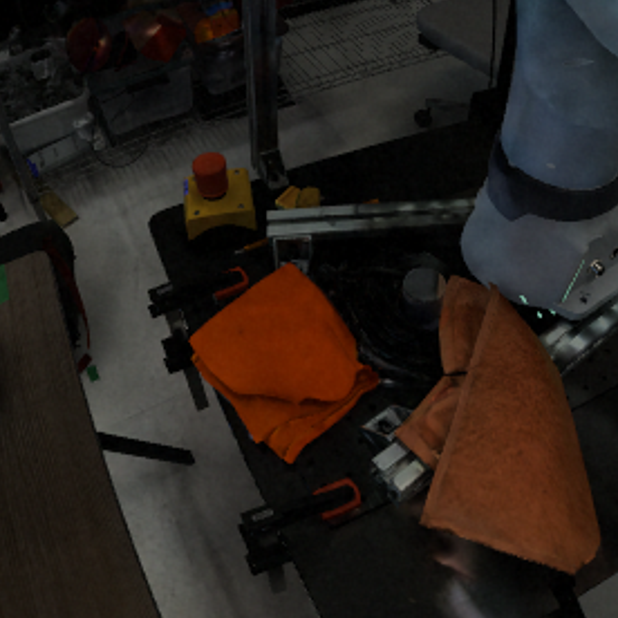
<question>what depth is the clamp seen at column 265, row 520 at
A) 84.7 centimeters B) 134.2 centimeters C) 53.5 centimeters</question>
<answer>C) 53.5 centimeters</answer>
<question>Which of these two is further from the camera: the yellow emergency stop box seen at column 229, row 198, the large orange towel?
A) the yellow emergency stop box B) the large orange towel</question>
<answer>A) the yellow emergency stop box</answer>
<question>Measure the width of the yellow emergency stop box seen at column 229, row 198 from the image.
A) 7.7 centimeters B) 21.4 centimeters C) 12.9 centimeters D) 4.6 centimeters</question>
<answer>A) 7.7 centimeters</answer>
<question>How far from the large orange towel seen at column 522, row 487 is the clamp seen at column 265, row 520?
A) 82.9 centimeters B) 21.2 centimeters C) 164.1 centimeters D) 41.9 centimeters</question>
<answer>B) 21.2 centimeters</answer>
